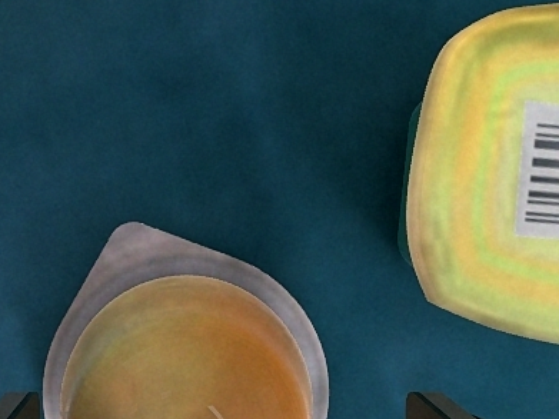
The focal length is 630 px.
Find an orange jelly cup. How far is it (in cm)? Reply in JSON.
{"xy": [166, 382], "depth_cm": 14.6}
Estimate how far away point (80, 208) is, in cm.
19.7
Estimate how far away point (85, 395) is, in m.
0.153
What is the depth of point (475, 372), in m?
0.198
